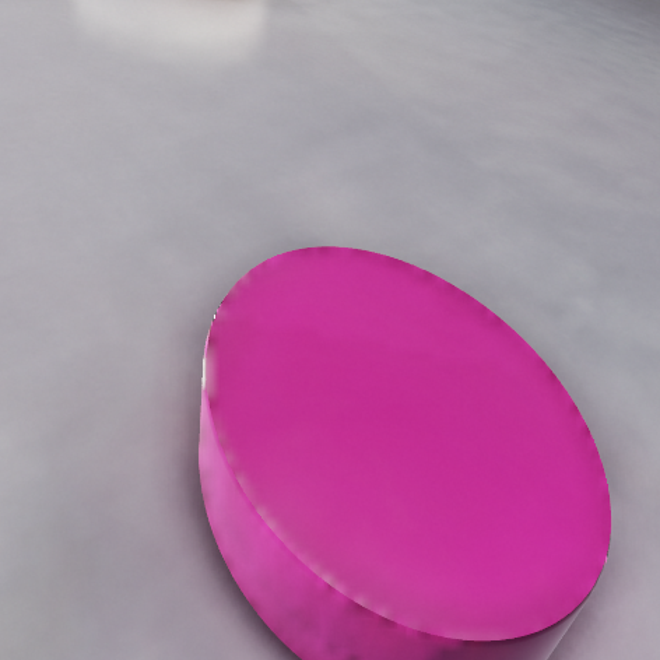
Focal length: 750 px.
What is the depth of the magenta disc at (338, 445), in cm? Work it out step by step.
Actual span ≈ 4.6 cm
Edge pixels: (204, 354), (580, 610)
Span in pixels = sqrt((580 - 204)^2 + (610 - 354)^2) = 455 px
Depth = focal length * actual span / span in pixels = 750 * 4.6 / 455 = 7.6 cm
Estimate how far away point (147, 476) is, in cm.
8.5
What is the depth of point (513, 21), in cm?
25.0
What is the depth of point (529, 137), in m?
0.181
